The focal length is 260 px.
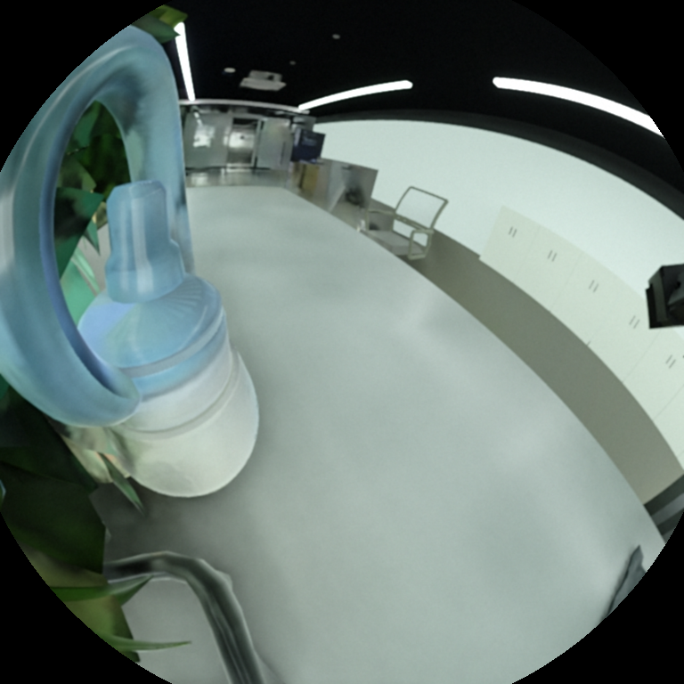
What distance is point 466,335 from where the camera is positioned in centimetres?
35.3

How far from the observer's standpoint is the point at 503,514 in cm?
15.3

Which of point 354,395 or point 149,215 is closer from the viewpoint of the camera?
point 149,215

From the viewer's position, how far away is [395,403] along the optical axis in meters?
0.227

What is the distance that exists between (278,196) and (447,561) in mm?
1056

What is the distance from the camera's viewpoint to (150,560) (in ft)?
0.187

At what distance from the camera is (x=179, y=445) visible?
0.275ft

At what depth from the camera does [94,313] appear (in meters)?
0.066

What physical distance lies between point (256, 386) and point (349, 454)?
0.303 ft

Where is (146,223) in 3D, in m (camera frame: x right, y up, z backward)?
(-0.068, 0.041, -0.067)

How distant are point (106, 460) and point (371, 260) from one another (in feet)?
1.621

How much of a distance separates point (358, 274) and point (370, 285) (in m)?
0.036

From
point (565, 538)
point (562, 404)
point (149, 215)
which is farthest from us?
point (562, 404)

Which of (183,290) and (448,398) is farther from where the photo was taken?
(448,398)

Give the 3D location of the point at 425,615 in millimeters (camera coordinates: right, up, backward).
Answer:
(51, -167, -92)

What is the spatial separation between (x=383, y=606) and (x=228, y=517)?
10.9 cm

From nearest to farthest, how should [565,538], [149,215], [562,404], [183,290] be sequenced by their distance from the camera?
[149,215] → [183,290] → [565,538] → [562,404]

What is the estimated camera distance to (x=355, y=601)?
9.8 centimetres

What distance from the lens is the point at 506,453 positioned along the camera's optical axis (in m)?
0.202

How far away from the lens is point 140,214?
6.3cm

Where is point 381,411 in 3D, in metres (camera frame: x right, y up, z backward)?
(0.034, -0.059, -0.217)

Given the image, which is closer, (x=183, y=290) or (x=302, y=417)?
(x=183, y=290)

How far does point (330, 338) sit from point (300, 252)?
23.9 centimetres
